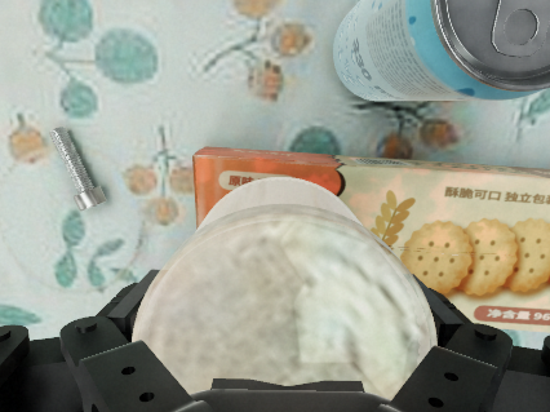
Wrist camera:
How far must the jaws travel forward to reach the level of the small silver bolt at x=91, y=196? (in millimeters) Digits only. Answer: 98
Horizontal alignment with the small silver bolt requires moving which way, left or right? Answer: left
